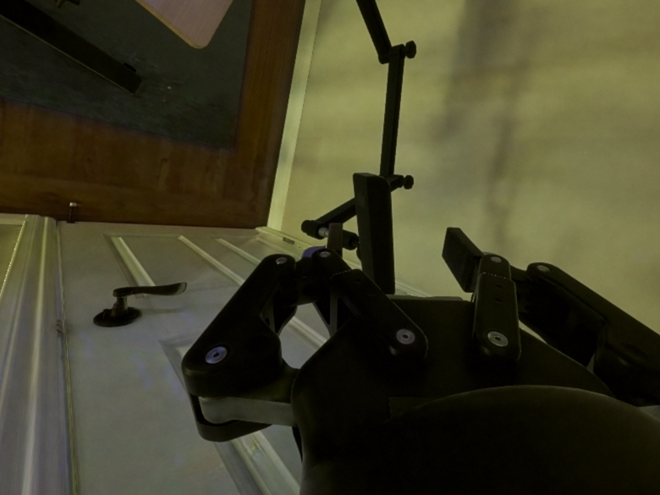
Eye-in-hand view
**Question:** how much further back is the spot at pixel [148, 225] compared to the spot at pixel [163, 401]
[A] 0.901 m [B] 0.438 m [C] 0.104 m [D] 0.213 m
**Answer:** [A] 0.901 m

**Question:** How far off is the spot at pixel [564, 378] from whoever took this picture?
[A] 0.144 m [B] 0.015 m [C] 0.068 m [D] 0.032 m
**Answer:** [C] 0.068 m

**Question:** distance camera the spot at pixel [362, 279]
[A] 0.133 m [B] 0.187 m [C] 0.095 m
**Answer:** [C] 0.095 m

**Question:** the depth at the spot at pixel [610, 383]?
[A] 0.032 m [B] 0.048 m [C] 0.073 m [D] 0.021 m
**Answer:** [C] 0.073 m

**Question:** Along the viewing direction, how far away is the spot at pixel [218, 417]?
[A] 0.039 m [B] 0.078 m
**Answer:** [B] 0.078 m

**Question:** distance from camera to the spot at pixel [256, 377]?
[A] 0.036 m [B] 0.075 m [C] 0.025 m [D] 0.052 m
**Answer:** [B] 0.075 m

